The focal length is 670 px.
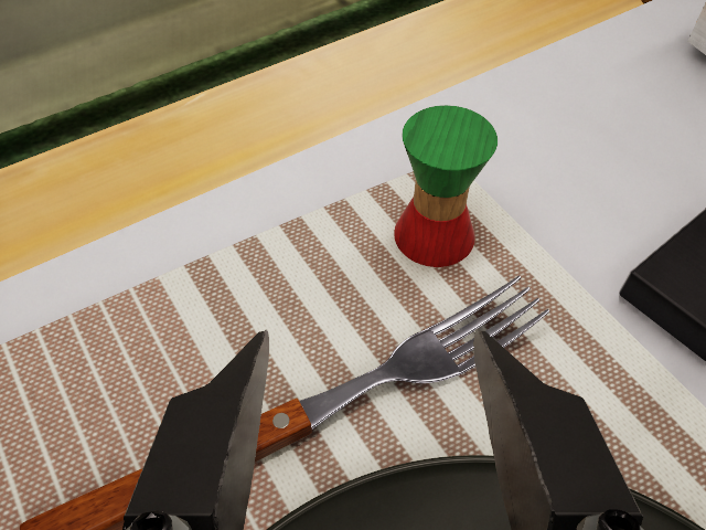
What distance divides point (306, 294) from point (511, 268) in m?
0.088

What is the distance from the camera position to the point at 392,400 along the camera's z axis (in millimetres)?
248

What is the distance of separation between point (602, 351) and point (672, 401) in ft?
0.098

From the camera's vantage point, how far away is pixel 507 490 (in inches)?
4.59

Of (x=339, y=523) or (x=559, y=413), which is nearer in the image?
(x=559, y=413)

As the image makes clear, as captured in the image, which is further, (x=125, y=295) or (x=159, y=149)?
(x=159, y=149)

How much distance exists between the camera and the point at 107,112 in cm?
127.2

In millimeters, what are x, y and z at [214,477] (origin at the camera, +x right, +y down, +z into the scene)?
(-20, 31, 97)

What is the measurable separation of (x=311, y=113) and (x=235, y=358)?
0.269 meters

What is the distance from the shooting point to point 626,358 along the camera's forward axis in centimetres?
25.9

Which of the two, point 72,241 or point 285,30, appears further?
point 285,30

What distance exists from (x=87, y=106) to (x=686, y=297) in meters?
1.250

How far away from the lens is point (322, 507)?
201mm

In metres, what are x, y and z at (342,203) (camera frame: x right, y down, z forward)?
(-0.005, -0.028, 0.307)

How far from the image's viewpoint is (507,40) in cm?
42.2

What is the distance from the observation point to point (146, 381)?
0.252 meters

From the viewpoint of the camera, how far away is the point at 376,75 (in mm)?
400
